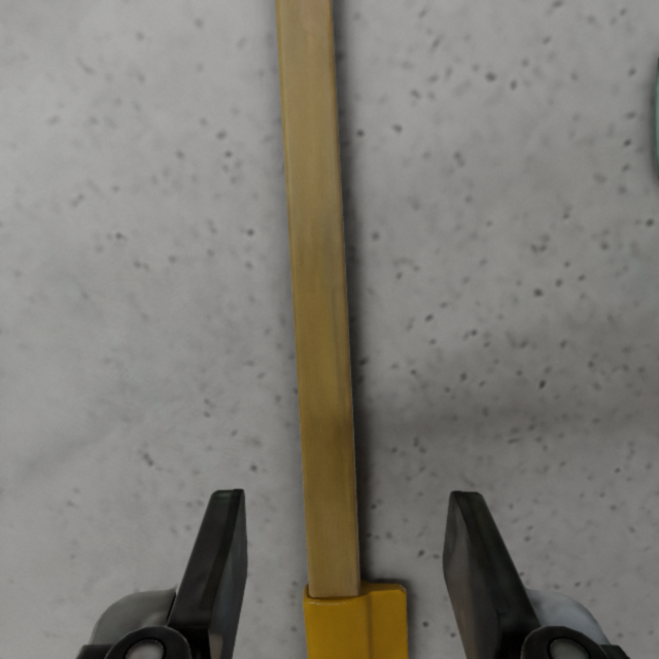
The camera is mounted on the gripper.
Input: Let me know the depth of the wooden-handled utensil @ <337, 590>.
Output: 18.1 centimeters
Input: Find which of the spot at pixel <437, 64> and the spot at pixel <262, 368> lies farther from the camera.
Output: the spot at pixel <262, 368>
Input: how far away is the spot at pixel <276, 75> from the camera in this shot
Output: 14.2 centimeters
Input: What is the Euclidean distance between the spot at pixel <276, 75> and the wooden-handled utensil @ <337, 590>?
Output: 15.6 centimeters
Input: Out of the spot at pixel <518, 631> and the spot at pixel <114, 298>, which one is the farther away?
Output: the spot at pixel <114, 298>
Input: I'd like to know the distance between the spot at pixel <518, 631> and the spot at pixel <437, 64>.
Output: 12.6 centimeters
Input: Please tell me the depth of the spot at pixel <324, 375> as seen from the camera.
Output: 15.8 centimeters
Input: If I'm looking through this camera, how far away is the spot at pixel <608, 48>?
Output: 14.0 centimeters
